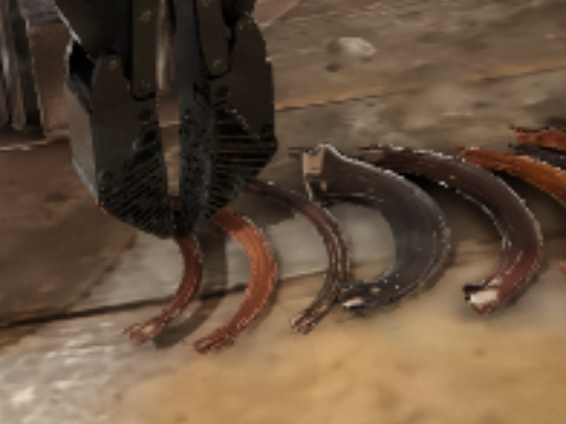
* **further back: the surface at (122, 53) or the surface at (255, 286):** The surface at (255, 286)
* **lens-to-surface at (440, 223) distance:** 44 centimeters
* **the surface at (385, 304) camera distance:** 41 centimeters
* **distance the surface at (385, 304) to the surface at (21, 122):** 19 centimeters
